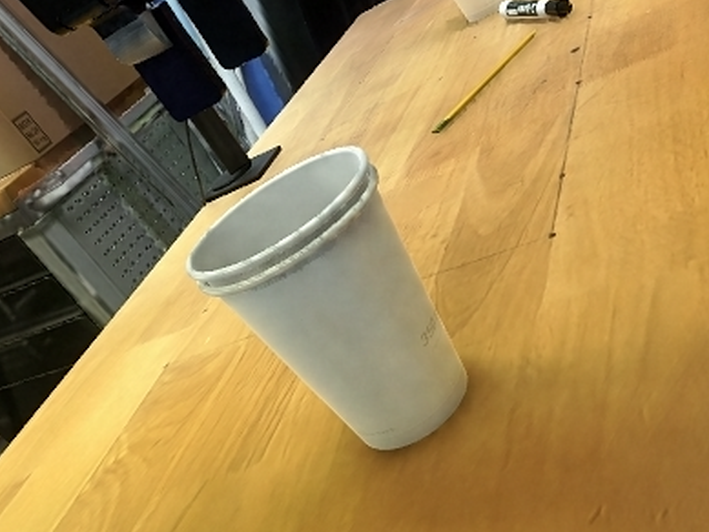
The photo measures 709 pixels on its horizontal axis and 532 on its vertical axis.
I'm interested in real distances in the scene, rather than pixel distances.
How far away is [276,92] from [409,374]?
5.479ft

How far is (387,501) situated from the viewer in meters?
0.34

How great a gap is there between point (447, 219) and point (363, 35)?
77.1cm

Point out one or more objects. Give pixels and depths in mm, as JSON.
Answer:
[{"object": "white cup", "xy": [367, 274], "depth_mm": 326}]

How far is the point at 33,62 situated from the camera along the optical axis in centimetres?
146.8

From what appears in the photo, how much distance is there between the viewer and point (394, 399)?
0.35m

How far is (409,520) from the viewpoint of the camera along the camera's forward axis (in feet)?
1.07

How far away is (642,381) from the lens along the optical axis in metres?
0.31

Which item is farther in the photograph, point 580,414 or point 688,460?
point 580,414

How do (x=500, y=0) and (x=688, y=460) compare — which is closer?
(x=688, y=460)

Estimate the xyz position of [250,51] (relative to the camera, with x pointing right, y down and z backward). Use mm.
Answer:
(-42, -88, -345)

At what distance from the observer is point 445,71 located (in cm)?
83.4

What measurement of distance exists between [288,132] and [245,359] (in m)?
0.51

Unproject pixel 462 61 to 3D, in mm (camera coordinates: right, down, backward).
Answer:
(111, -209, -834)

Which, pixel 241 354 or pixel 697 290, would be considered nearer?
pixel 697 290

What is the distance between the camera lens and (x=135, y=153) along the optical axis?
1529mm

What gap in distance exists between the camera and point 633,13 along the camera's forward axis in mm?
669

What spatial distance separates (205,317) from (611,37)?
394 mm
